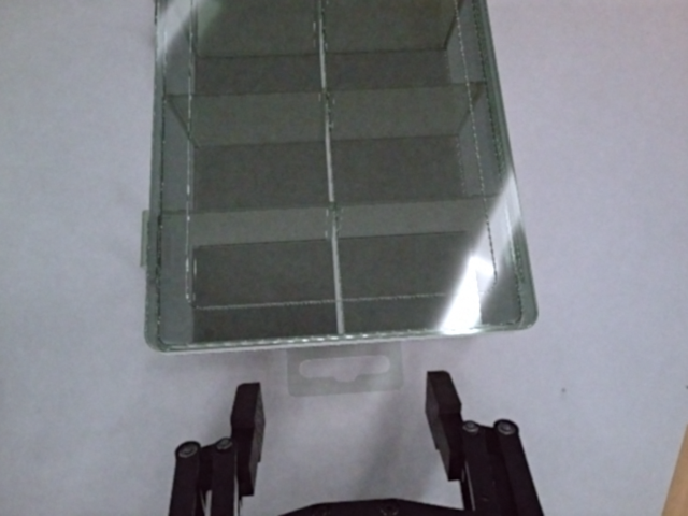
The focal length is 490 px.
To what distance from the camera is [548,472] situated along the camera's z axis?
0.657 ft

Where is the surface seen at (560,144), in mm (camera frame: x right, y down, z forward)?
(105, -55, 238)

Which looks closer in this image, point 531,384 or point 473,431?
point 473,431

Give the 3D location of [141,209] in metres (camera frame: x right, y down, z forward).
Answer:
(-0.092, -0.022, 0.224)

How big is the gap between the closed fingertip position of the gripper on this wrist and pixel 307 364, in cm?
4.4

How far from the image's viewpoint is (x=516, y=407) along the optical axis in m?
0.21

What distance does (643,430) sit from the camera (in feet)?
0.67

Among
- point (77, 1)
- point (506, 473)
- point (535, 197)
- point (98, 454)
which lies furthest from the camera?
point (77, 1)

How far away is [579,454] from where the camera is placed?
7.96 inches

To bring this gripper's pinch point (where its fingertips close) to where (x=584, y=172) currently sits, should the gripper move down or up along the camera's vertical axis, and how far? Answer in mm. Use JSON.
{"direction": "up", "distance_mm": 91}

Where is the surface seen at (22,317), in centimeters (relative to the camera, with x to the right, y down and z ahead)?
(-13.8, 2.6, 21.0)

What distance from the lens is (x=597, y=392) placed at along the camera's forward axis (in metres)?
0.21

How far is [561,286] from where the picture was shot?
22.0 centimetres

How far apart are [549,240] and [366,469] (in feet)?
0.43

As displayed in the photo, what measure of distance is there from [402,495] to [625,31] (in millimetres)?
253

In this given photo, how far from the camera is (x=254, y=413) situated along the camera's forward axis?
0.501 feet

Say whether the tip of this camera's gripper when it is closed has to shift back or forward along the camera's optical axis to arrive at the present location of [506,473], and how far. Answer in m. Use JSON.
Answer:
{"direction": "back", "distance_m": 0.038}

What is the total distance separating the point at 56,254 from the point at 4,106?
3.18 inches

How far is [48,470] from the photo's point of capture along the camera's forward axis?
19.5 cm

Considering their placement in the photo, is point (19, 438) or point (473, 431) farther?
point (19, 438)

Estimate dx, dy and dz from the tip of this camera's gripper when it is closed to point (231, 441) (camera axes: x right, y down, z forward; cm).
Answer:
(-3.3, 0.3, -2.5)

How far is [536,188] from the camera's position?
0.761 ft

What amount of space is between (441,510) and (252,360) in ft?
0.37

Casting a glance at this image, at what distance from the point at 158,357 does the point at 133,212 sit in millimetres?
67

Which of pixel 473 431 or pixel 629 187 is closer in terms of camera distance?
pixel 473 431

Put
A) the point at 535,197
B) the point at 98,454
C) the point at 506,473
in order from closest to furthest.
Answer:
the point at 506,473 < the point at 98,454 < the point at 535,197

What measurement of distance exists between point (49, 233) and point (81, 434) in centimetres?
8.9
